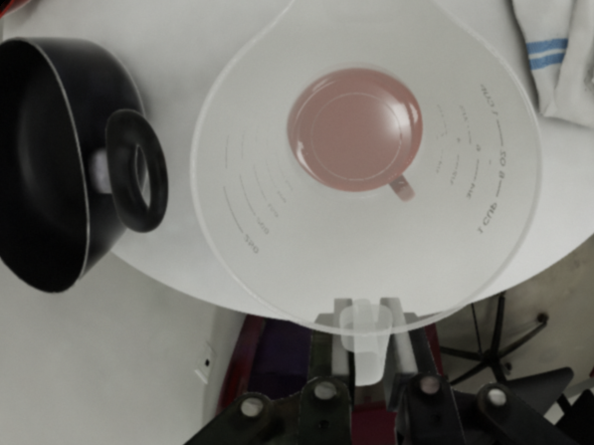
To be in line with the black cooking pot at (28, 185), the fingertips should slide 40.8 cm left.
To face the white tea towel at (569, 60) head-on, the hand should translate 19.6 cm right and 14.8 cm up.
From the hand camera's perspective, the black cooking pot at (28, 185) is offset from the gripper centerline by 5.1 cm up.
